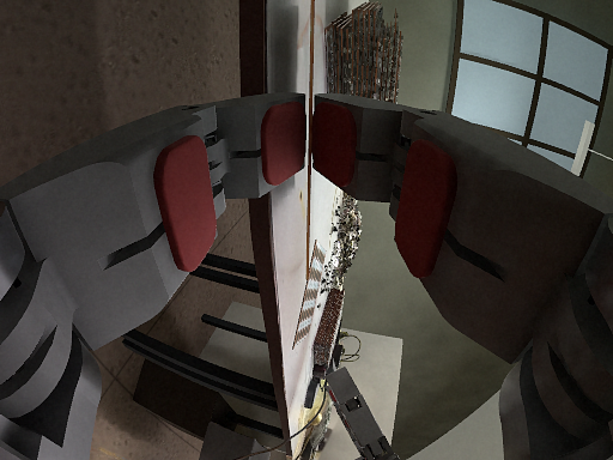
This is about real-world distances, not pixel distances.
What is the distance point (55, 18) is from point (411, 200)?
0.971 m

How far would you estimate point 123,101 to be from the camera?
784 millimetres

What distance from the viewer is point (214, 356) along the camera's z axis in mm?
1585

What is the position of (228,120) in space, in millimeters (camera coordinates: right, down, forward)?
(-26, -36, 89)

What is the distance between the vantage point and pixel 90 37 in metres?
0.559

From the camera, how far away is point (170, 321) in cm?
127.1

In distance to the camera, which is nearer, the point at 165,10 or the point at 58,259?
the point at 58,259

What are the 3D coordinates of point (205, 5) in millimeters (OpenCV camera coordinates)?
(-468, -1040, 1002)

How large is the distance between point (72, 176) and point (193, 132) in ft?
0.110

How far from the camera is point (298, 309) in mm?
367

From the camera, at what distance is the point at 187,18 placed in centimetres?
93.2

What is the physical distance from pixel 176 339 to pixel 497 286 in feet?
5.160

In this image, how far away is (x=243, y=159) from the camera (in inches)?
3.83

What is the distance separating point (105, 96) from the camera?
27.70 inches

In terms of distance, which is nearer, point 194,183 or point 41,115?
point 194,183

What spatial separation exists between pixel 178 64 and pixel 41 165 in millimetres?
1261

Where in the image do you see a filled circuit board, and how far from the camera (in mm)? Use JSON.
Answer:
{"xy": [354, 68], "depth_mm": 300}

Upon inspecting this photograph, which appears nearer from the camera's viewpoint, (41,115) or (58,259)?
(58,259)
